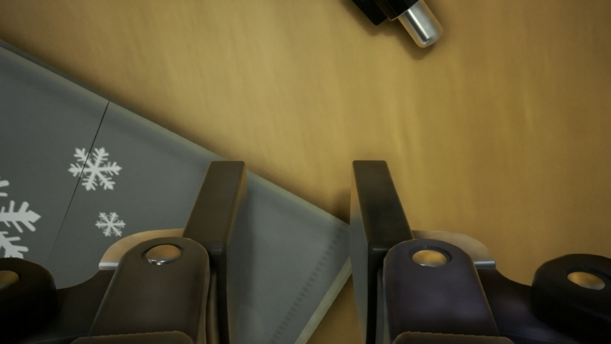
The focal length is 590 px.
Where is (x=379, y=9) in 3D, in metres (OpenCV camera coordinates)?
(0.017, -0.037, 0.136)

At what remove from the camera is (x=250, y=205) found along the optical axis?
15.5 centimetres

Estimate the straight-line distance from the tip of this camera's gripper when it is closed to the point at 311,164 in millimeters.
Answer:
33

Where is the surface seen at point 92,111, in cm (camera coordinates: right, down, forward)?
(-5.3, -1.5, 14.7)

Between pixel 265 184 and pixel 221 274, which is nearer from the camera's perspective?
pixel 221 274

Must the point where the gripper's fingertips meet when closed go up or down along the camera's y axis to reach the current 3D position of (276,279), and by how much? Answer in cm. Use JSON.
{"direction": "down", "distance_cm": 2.2}

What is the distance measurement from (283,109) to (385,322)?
9.1 cm

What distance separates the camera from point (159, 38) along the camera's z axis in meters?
0.150

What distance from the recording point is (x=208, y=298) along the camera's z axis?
0.080 m

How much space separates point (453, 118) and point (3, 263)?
0.355 feet

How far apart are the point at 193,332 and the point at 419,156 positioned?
10.0 centimetres

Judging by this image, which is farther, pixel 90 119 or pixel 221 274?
pixel 90 119

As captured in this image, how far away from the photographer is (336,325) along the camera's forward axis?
0.170 metres

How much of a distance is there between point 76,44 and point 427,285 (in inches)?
4.69

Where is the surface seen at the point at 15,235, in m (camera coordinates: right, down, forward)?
(-0.080, 0.017, 0.163)

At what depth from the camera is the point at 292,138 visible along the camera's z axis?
15.5 centimetres

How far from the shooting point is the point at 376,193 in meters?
0.104

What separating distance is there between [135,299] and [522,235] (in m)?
0.117

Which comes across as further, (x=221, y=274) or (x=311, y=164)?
(x=311, y=164)

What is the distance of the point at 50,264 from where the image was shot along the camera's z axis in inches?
6.53

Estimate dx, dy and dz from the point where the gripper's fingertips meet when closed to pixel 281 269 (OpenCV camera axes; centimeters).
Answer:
(-0.5, 1.9, 3.6)

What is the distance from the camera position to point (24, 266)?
0.249 ft

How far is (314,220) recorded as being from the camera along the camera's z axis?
156mm

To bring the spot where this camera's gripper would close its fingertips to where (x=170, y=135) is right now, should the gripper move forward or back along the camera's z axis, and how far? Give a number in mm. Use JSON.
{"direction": "forward", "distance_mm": 24}

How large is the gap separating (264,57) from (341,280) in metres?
0.062
